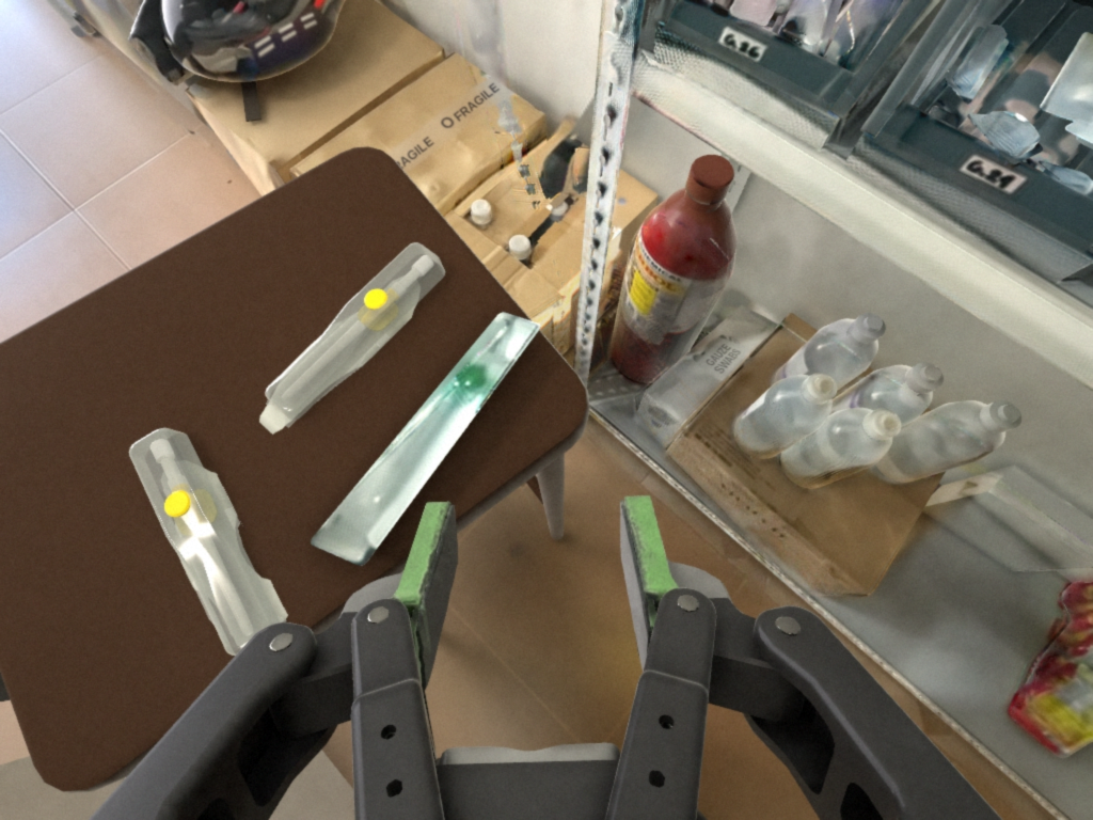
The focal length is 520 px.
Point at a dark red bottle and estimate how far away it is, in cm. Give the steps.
Pixel: (664, 311)
Opposite edges: (624, 275), (718, 299)
Size in the image = sqrt((718 - 624)^2 + (299 - 275)^2) = 97 px
True size: about 13.4 cm
Depth = focal length * true size / size in the image = 520 * 13.4 / 97 = 71.8 cm
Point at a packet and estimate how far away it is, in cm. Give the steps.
Pixel: (455, 413)
Opposite edges: (335, 555), (530, 320)
Size in the image = sqrt((530 - 335)^2 + (555 - 320)^2) = 305 px
True size: about 14.1 cm
Depth = focal length * true size / size in the image = 520 * 14.1 / 305 = 24.0 cm
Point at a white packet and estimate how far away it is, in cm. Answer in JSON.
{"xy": [208, 567], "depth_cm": 23.7}
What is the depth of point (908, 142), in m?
0.261
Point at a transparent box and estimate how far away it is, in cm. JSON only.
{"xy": [1057, 532], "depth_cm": 72.5}
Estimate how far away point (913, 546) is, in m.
0.870
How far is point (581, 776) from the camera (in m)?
0.082
